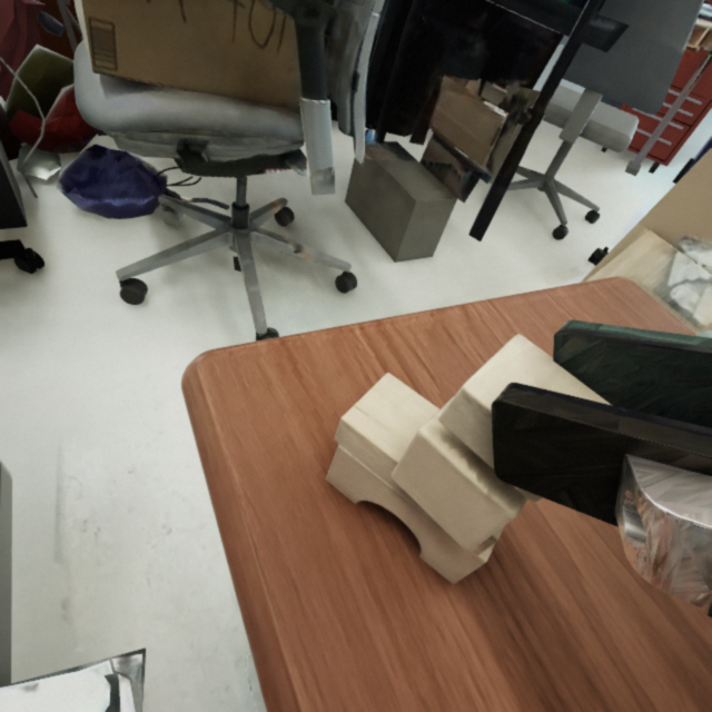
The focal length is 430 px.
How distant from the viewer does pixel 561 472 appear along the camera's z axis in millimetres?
80

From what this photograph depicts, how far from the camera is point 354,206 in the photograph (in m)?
1.749

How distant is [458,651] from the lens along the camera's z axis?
14.4 centimetres

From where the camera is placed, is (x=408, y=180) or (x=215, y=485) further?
(x=408, y=180)

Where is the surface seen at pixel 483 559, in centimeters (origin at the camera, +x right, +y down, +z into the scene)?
(4.1, 6.5, 13.6)

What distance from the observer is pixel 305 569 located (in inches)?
5.90

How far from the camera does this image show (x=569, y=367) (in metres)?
0.106

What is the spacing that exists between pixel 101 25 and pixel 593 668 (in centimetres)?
96.1

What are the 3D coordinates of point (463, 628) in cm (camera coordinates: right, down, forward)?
(3.7, 9.5, 14.9)

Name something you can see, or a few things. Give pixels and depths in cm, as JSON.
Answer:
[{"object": "dark grey box", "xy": [423, 203], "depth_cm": 143.2}, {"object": "black chair", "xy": [26, 256], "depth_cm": 114.4}, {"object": "grey chair", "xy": [203, 147], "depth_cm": 79.1}, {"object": "cardboard sheet", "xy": [690, 194], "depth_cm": 32.9}, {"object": "wooden arch block", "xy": [448, 559], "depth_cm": 14.8}]

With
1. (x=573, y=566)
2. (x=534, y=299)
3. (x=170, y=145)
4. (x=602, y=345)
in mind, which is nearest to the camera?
(x=602, y=345)

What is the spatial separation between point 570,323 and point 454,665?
0.117m

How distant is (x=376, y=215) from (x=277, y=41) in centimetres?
85.8

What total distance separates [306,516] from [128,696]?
8.1 cm

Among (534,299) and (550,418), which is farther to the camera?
(534,299)

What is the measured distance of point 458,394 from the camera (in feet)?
0.316

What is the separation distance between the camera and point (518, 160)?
1.057 meters

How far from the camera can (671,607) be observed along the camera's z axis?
17.0 centimetres
